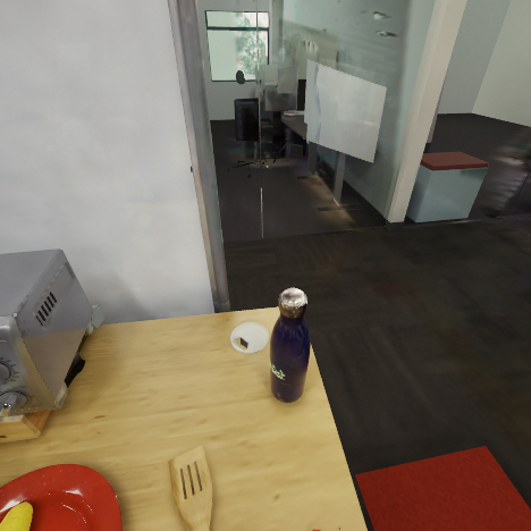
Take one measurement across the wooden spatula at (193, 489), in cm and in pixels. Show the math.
Real span ≈ 6.2 cm
Endpoints: (172, 493), (213, 486)
Span in pixels = √((213 − 172)² + (493 − 486)²) = 42 px
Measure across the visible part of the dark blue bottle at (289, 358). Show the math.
Real span ≈ 6.8 cm
Endpoints: (269, 357), (308, 359)
Span in pixels = √((308 − 269)² + (359 − 357)²) = 39 px
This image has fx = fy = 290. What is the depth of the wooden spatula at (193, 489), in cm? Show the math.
Distance = focal length × real span ÷ span in pixels = 290 × 6.2 ÷ 42 = 42.8 cm
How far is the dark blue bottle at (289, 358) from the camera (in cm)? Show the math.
Distance = focal length × real span ÷ span in pixels = 290 × 6.8 ÷ 39 = 50.6 cm
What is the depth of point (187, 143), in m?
0.599
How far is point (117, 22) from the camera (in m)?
0.481
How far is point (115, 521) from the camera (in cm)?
41.4
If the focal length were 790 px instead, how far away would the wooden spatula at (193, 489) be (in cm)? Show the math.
Distance = focal length × real span ÷ span in pixels = 790 × 6.2 ÷ 42 = 116.6 cm
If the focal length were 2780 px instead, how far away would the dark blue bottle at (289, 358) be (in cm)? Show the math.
Distance = focal length × real span ÷ span in pixels = 2780 × 6.8 ÷ 39 = 484.7 cm
